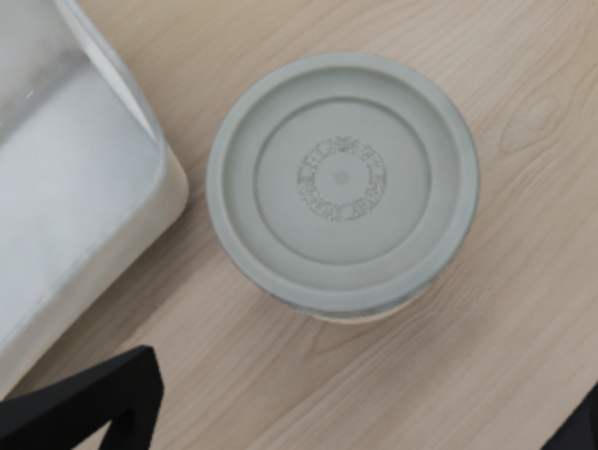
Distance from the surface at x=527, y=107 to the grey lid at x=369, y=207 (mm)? 134
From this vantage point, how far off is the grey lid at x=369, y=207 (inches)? 5.7
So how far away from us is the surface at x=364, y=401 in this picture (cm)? 20.6
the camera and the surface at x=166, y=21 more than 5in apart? Yes
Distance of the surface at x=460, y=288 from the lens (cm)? 21.2
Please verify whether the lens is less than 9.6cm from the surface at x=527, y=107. No
